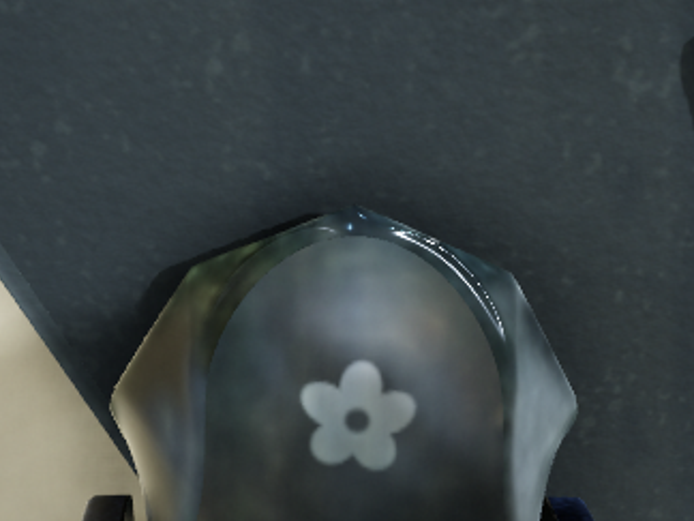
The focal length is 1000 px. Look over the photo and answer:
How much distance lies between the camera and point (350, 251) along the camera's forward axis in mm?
132

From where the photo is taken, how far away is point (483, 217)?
15.5cm

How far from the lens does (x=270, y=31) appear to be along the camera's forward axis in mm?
136

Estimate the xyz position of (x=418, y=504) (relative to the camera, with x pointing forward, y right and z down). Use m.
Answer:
(0.126, 0.009, 0.031)

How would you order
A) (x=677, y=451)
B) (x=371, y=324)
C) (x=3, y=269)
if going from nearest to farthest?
(x=371, y=324), (x=3, y=269), (x=677, y=451)

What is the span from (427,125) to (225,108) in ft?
0.096

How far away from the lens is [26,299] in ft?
0.515

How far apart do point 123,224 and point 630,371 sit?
0.088 meters

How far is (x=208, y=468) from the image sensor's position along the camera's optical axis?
5.07 inches

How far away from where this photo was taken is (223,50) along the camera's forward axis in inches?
5.41

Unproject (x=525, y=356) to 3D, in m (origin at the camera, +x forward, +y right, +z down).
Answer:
(0.139, 0.024, 0.013)

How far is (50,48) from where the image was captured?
0.444ft

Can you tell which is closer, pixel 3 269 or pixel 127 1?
pixel 127 1

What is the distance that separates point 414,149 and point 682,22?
0.131ft

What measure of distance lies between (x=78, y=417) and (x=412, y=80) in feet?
0.279

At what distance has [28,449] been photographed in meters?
0.179

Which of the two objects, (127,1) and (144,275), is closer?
(127,1)

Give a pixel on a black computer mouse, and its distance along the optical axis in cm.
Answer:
(305, 507), 12.5 cm
